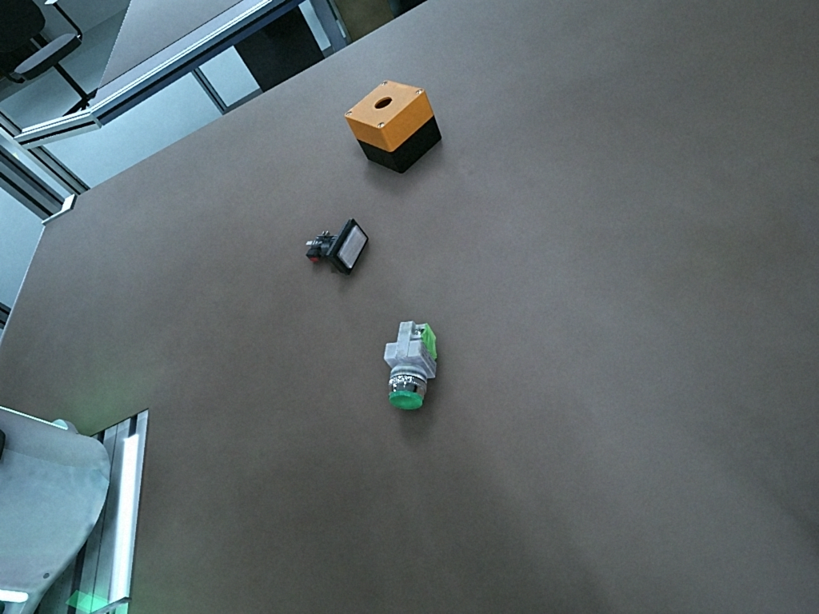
What does the push button switch located at 407,380 measure across? Answer in a sentence.
A gripper closing on the push button switch located at 407,380 needs an opening of about 3.9 cm.
What's the real length of the push button switch located at 407,380, longest dimension? Answer in a sentence.
The estimated length of the push button switch located at 407,380 is 6.8 cm.
How much distance separates the camera from the push button switch located at 407,380? Answer in a sentence.
From the lens, the push button switch located at 407,380 is about 36.1 cm away.
